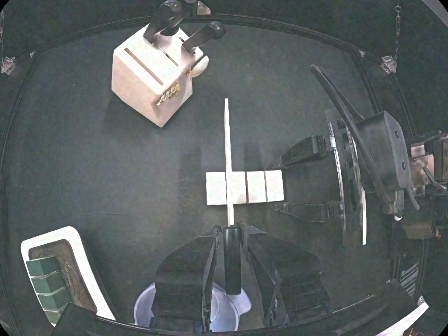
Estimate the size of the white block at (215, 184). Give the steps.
True span ≈ 3.7 cm
Endpoints: (215, 172), (216, 204)
Span in the image = √((216 - 215)² + (204 - 172)²) = 32 px
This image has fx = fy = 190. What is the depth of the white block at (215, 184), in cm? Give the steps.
Distance from the camera = focal length · true span / span in the image = 190 · 3.7 / 32 = 22.0 cm
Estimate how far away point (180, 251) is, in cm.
8.6
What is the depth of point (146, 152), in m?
0.246
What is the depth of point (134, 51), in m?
0.136
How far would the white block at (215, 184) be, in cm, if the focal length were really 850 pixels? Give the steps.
Distance from the camera = focal length · true span / span in the image = 850 · 3.7 / 32 = 98.3 cm
